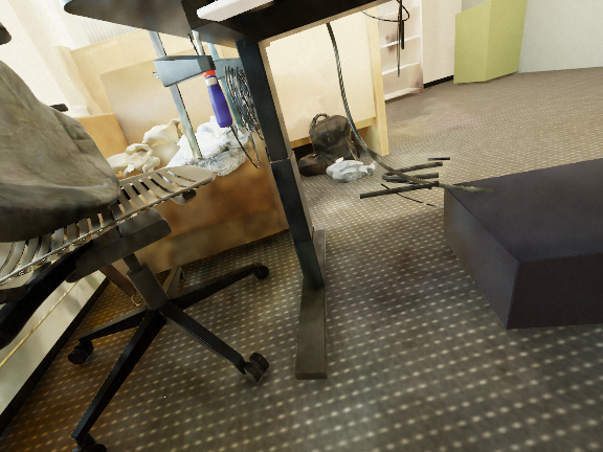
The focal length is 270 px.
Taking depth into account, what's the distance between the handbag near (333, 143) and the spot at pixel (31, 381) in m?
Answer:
1.570 meters
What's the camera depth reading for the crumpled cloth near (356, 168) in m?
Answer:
1.482 meters
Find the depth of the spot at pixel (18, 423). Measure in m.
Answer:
0.628 meters
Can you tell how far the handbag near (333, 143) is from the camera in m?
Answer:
1.575 meters
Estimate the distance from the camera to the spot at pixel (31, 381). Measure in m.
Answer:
0.711 meters
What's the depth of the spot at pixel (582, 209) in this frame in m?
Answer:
0.570 meters
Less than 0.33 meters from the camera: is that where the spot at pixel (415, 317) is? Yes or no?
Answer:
no
